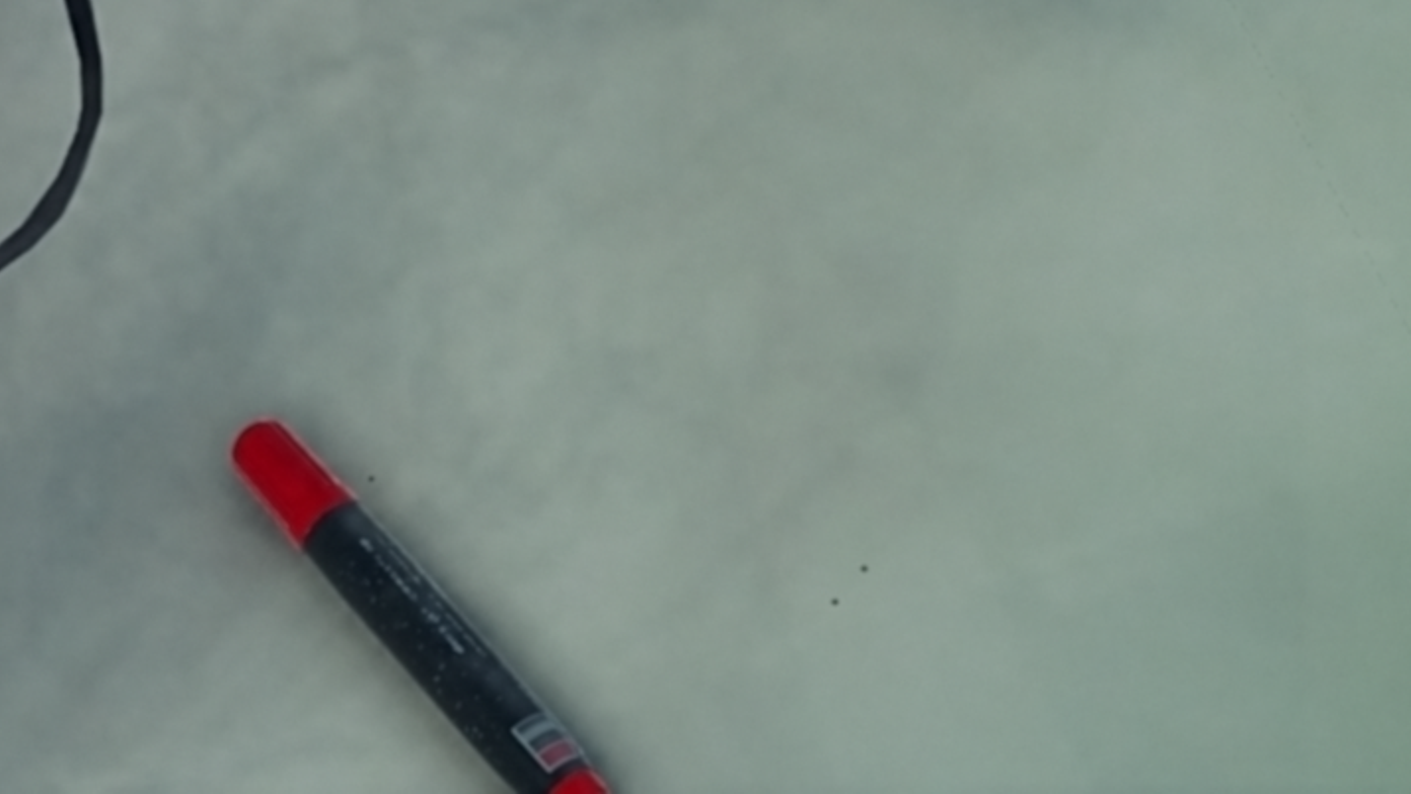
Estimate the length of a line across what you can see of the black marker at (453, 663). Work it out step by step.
Physical span ≈ 1.8 cm
Opposite edges: (422, 691), (482, 638)
Span in pixels = sqrt((482 - 422)^2 + (691 - 638)^2) = 80 px
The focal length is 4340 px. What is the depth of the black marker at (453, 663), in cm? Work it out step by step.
Depth = focal length * physical span / span in pixels = 4340 * 1.8 / 80 = 97.7 cm
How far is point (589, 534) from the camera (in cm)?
102.7
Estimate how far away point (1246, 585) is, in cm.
100.5
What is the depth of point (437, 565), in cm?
102.4
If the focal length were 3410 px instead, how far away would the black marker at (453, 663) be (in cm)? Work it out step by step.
Depth = focal length * physical span / span in pixels = 3410 * 1.8 / 80 = 76.7 cm
